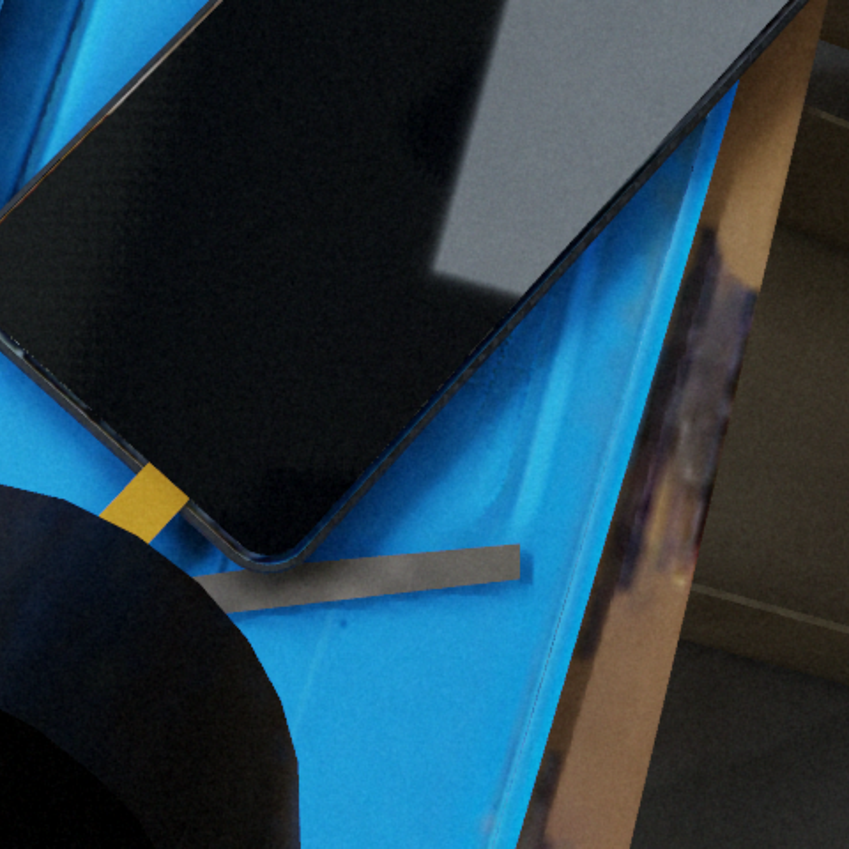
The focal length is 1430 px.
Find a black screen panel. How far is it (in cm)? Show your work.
Position in the image: (455, 168)
Opposite edges: (193, 31), (505, 313)
Apparent size = √((505 − 193)² + (313 − 31)²) = 421 px
Actual size ≈ 7.2 cm
Distance = focal length × actual size / apparent size = 1430 × 7.2 / 421 = 24.5 cm
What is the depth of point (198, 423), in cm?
23.5
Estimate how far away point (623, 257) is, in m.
0.254
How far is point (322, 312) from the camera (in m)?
0.239
